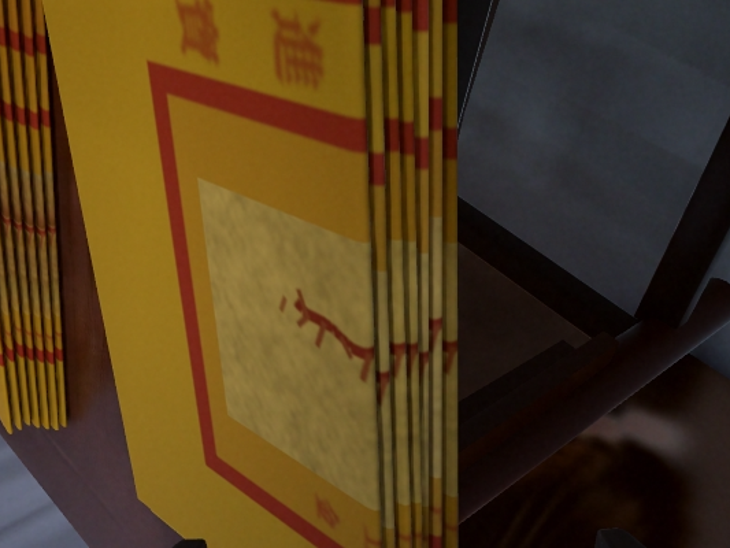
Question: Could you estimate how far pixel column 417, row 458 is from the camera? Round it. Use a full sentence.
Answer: The estimated depth of pixel column 417, row 458 from the camera is 21 cm.

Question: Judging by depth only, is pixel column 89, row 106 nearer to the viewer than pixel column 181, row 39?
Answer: no

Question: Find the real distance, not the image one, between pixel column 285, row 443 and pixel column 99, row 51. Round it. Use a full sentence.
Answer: The vector from pixel column 285, row 443 to pixel column 99, row 51 has a length of 11 cm.

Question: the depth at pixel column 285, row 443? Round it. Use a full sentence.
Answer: From the look of it, pixel column 285, row 443 is 23 cm from the camera.

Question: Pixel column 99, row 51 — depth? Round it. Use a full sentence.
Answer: Pixel column 99, row 51 has a depth from the camera of 23 cm.

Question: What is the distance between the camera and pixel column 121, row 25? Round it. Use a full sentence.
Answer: Relative to the camera, pixel column 121, row 25 sits at a depth of 21 cm.

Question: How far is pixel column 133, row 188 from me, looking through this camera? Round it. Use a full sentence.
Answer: The camera's distance to pixel column 133, row 188 comes out to 24 cm.

